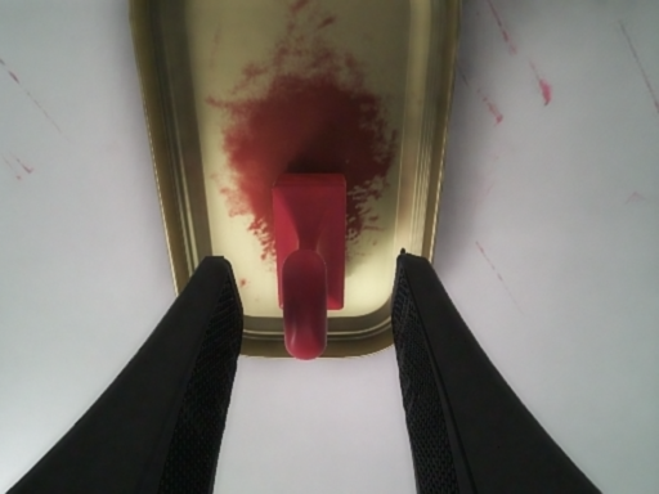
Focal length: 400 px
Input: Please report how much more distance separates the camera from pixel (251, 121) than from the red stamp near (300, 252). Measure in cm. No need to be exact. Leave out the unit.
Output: 4
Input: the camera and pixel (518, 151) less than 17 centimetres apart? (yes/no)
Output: yes
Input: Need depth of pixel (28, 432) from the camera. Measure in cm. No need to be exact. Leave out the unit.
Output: 18
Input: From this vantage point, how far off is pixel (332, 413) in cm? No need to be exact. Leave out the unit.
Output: 17
